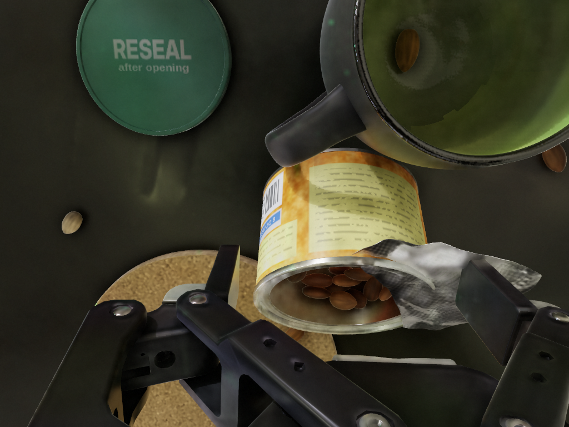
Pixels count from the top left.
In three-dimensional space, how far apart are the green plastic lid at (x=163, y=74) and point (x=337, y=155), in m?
About 0.115 m apart.

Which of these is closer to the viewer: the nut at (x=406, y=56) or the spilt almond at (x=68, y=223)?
Pretty sure it's the nut.

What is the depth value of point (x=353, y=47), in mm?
129 mm or so.

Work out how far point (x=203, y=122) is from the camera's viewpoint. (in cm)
Looks like 24.4 cm.

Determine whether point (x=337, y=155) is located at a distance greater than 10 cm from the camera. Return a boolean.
True

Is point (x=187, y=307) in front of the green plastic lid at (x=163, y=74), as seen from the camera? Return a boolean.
True

